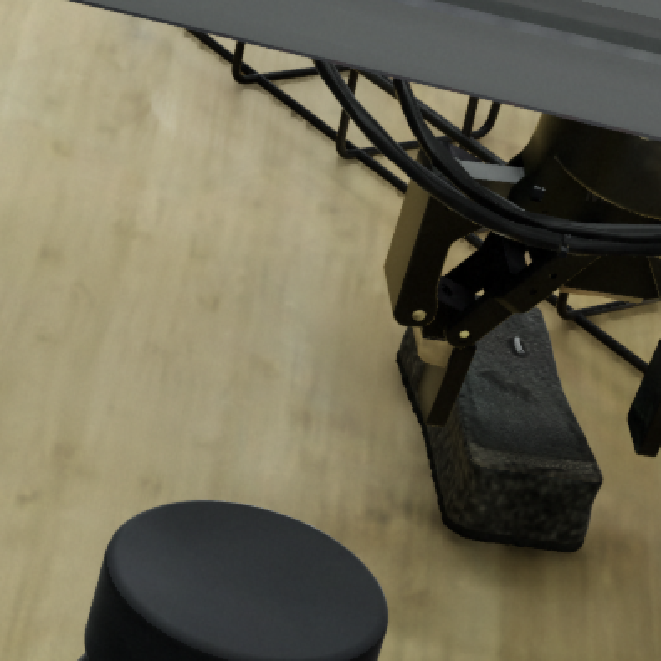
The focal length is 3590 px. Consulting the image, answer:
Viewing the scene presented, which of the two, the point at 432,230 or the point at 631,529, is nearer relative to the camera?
the point at 432,230

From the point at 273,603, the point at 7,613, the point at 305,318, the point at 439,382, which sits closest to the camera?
the point at 273,603

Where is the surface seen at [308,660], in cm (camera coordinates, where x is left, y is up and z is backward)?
(0.5, -7.6, -83.1)

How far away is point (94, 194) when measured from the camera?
4.578 ft

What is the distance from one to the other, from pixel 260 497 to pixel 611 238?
0.721ft

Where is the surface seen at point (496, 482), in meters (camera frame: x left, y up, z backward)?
(-0.057, -0.052, -1.230)

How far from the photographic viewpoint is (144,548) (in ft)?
2.80

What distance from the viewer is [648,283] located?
119.7 cm

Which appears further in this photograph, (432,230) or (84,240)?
(84,240)

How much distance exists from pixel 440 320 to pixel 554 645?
0.12m

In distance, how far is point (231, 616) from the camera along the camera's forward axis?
838 millimetres

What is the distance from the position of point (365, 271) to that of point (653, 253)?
0.34 meters

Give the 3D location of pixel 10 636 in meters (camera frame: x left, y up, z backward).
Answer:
(0.100, -0.096, -1.122)

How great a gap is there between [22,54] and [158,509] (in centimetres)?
64.4

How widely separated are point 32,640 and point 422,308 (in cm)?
17.4

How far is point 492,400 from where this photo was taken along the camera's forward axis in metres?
1.27

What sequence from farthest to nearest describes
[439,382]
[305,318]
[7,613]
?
[305,318]
[439,382]
[7,613]

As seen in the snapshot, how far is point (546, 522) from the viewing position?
1241 millimetres

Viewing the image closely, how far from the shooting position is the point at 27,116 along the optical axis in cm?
144.0

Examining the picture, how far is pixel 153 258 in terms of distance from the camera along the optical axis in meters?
1.36

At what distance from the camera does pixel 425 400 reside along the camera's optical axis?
4.037 feet

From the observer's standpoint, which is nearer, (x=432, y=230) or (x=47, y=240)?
(x=432, y=230)

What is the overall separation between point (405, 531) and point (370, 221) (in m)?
0.23
